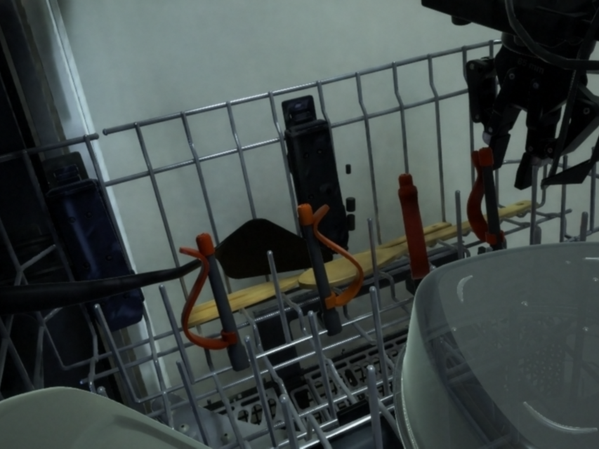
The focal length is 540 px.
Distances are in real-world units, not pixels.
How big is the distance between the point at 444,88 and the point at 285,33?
228mm

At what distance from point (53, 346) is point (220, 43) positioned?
13.64 inches

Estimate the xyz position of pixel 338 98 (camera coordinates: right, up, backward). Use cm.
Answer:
(4.7, 15.2, -65.5)

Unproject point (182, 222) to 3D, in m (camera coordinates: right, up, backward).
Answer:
(-0.137, 0.003, -0.638)

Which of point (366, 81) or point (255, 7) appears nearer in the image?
point (255, 7)

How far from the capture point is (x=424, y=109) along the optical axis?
703 millimetres

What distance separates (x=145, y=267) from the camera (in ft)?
2.101

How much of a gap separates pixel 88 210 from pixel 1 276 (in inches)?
4.46

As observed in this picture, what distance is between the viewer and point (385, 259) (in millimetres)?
511

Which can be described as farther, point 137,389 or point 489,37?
point 489,37

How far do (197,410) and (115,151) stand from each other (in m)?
0.353

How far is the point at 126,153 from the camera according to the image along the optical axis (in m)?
0.590

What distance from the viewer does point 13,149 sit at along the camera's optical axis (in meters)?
0.464

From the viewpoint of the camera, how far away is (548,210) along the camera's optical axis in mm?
843

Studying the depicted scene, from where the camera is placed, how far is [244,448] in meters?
0.313

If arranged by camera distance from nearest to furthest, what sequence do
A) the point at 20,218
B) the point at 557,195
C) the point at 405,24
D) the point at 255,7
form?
1. the point at 20,218
2. the point at 255,7
3. the point at 405,24
4. the point at 557,195

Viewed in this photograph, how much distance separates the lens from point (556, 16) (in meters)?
0.339
